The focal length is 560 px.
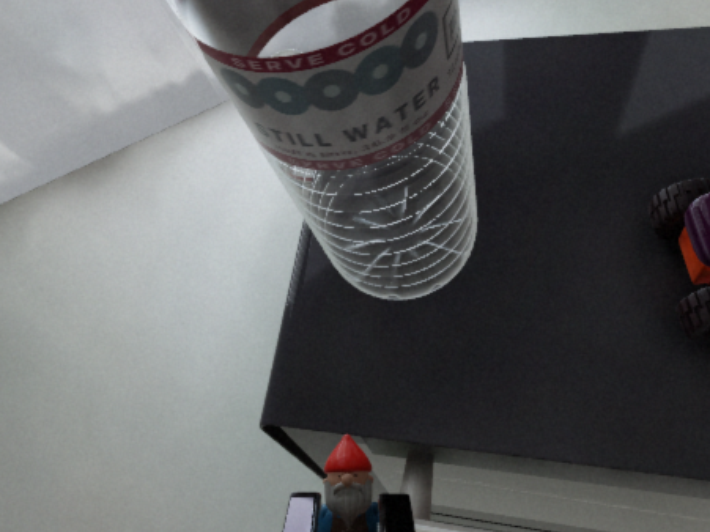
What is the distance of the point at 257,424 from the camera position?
44.0 centimetres

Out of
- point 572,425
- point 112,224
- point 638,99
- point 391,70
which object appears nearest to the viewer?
point 391,70

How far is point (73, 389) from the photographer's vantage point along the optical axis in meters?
0.491

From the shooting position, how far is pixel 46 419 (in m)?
0.485

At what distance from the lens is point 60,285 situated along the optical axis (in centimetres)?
54.3

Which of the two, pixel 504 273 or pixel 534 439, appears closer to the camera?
pixel 534 439

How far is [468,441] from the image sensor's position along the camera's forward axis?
0.206 metres

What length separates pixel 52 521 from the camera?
0.444 meters

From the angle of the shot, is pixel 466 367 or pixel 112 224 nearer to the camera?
pixel 466 367

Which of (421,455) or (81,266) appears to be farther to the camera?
(81,266)

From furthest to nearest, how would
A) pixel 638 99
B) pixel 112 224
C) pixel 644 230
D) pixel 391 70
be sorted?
pixel 112 224 → pixel 638 99 → pixel 644 230 → pixel 391 70

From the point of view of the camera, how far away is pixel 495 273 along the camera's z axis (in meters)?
0.231

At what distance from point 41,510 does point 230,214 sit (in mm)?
294

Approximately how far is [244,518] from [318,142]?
1.177ft

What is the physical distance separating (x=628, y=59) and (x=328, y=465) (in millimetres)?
233

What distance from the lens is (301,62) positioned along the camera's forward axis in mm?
113

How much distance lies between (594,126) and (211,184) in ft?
1.285

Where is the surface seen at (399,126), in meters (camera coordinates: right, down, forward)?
(0.011, -0.034, 0.136)

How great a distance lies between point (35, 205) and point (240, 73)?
571 mm

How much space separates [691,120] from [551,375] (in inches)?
5.04

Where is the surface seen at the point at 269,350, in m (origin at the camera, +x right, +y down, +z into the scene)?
(-0.071, 0.070, 0.464)

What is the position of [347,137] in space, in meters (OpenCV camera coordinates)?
(-0.002, -0.031, 0.134)

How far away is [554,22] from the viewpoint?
53.9 centimetres
